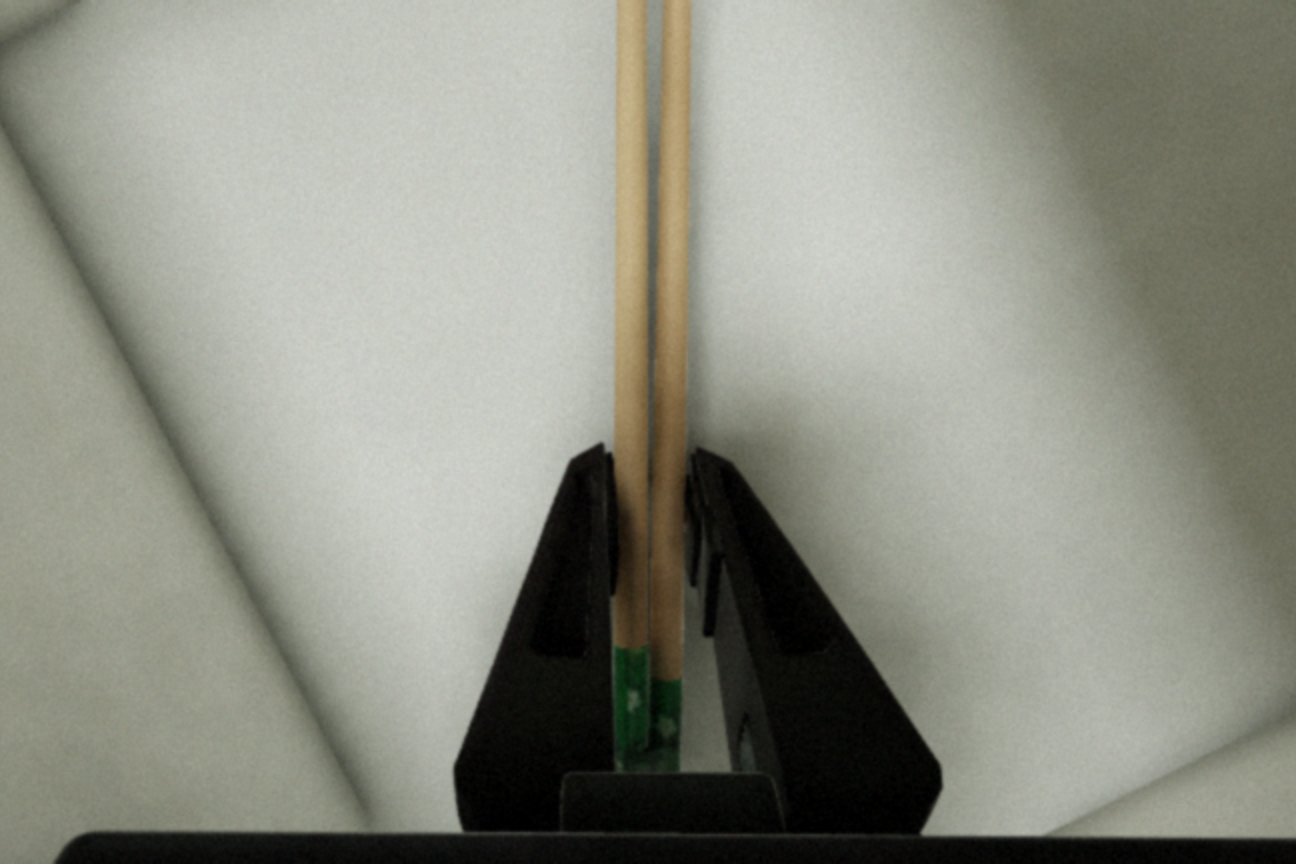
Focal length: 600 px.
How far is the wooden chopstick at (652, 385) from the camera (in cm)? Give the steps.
Actual size: about 1.4 cm
Edges: (614, 385), (687, 386)
Size in the image = sqrt((687 - 614)^2 + (386 - 385)^2) = 73 px
Depth = focal length * actual size / size in the image = 600 * 1.4 / 73 = 11.5 cm
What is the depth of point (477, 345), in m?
0.145
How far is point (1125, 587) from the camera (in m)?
0.148
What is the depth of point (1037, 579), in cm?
14.7
